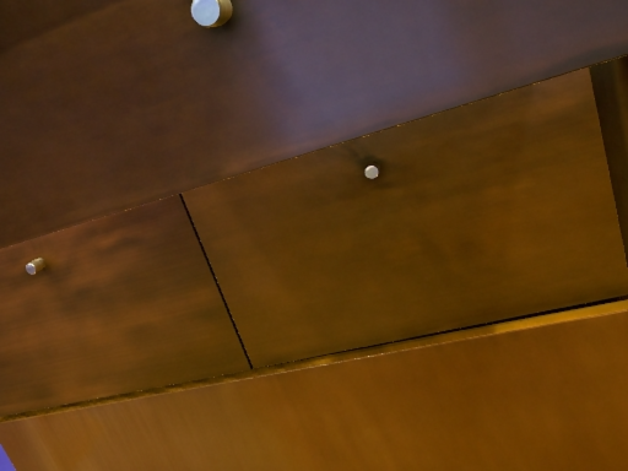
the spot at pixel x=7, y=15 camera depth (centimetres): 23.4
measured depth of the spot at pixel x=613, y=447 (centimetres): 49.7
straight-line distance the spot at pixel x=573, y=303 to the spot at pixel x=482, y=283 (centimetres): 7.6
